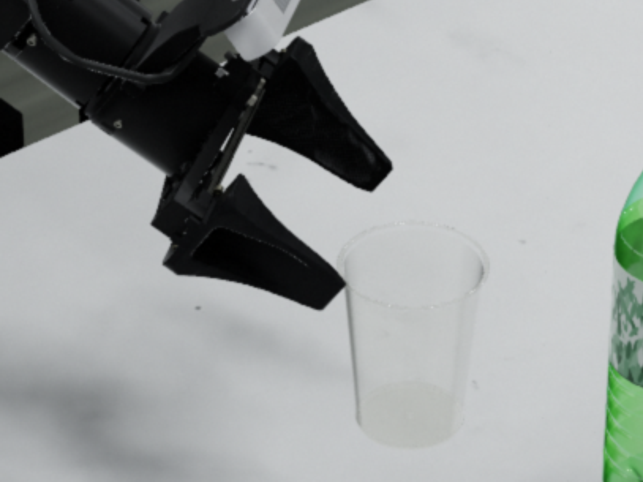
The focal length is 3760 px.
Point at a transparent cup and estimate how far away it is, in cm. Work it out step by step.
Position in the image: (414, 272)
Edge pixels: (413, 221), (413, 449)
Apparent size = 449 − 221 = 228 px
Physical size ≈ 11.1 cm
Distance from the camera = focal length × physical size ÷ apparent size = 3760 × 11.1 ÷ 228 = 183.1 cm
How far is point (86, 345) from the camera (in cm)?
189.1
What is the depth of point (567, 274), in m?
1.97
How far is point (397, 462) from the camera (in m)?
1.83
